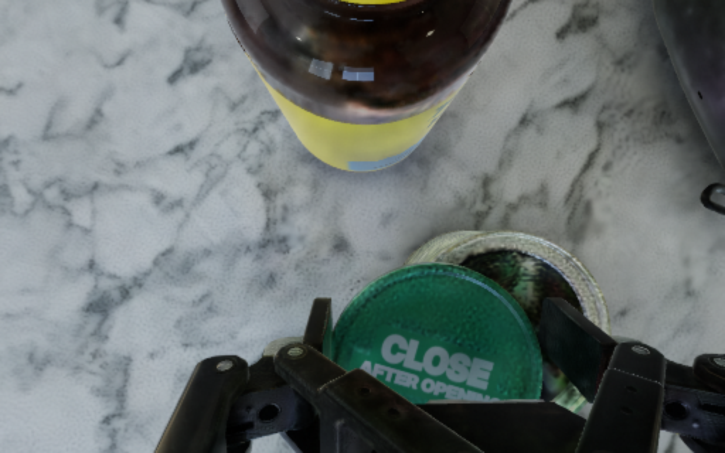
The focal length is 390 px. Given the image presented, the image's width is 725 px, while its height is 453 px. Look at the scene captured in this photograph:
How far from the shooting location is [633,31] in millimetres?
223

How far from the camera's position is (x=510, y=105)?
0.222 m

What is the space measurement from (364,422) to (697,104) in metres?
0.236

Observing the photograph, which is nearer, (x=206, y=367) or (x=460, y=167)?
(x=206, y=367)

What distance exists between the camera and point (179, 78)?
0.717 ft

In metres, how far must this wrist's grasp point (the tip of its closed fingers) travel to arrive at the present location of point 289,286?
0.087

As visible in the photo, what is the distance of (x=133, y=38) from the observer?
0.716 feet

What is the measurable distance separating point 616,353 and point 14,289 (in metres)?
0.288

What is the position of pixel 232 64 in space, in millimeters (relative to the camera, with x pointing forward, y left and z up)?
(219, 74, 92)

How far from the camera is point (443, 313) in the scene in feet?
0.500

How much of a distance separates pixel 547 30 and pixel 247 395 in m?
0.241

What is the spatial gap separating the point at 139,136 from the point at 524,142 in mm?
219

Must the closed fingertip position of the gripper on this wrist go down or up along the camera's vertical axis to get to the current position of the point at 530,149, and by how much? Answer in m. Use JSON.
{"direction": "up", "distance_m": 0.079}

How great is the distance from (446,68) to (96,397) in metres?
0.249

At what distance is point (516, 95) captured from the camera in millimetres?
222

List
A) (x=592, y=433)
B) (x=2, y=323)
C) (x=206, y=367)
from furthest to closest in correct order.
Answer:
(x=2, y=323) → (x=206, y=367) → (x=592, y=433)

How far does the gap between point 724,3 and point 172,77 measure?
0.272 m

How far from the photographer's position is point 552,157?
222mm

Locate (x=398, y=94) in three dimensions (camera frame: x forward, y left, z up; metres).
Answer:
(0.096, -0.009, 0.033)

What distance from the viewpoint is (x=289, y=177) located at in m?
0.219

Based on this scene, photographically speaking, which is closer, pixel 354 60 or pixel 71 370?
pixel 354 60

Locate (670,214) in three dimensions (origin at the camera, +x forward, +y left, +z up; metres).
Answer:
(0.223, -0.178, 0.007)

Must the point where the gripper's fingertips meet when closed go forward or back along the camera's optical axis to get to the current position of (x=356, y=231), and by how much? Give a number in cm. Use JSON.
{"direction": "forward", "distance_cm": 5.0}

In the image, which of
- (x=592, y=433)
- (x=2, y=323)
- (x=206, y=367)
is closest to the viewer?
(x=592, y=433)

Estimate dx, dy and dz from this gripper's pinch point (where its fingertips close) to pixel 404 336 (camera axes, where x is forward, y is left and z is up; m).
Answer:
(-0.017, 0.013, -0.009)

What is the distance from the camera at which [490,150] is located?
0.726 ft

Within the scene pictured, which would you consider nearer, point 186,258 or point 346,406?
point 346,406
